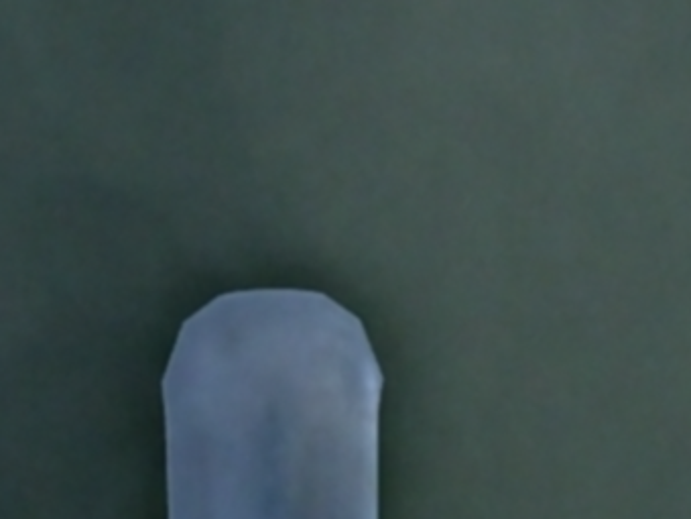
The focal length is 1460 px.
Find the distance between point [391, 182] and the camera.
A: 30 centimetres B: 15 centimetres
B
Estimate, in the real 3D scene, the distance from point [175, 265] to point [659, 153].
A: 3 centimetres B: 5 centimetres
B
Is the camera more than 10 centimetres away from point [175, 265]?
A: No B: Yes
B
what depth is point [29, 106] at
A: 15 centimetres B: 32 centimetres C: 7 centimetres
A
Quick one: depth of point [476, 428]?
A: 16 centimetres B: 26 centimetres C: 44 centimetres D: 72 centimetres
A
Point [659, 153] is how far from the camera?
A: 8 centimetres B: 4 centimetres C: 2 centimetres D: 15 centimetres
D
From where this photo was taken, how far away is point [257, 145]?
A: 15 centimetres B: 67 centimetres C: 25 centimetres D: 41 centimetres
A
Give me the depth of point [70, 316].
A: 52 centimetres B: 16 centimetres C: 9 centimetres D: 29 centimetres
B
